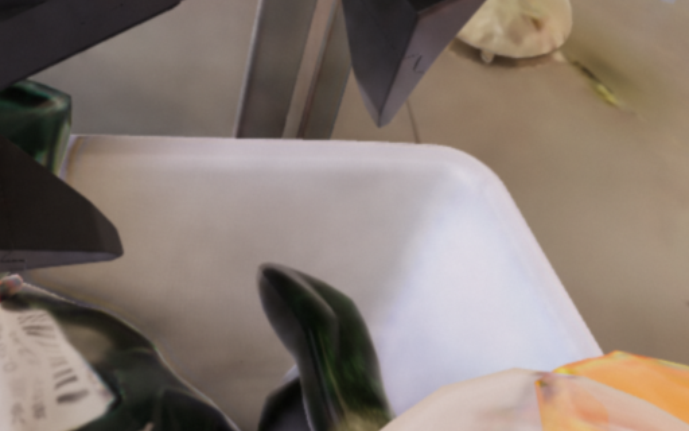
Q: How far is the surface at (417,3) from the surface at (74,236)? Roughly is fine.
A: That's roughly 4 in.
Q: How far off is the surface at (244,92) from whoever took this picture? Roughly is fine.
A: It's 15 in away.
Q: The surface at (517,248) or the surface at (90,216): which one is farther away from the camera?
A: My answer is the surface at (517,248).
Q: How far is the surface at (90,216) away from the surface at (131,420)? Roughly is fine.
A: Approximately 6 in.
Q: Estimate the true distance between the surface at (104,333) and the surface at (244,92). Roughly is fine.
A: approx 6 in
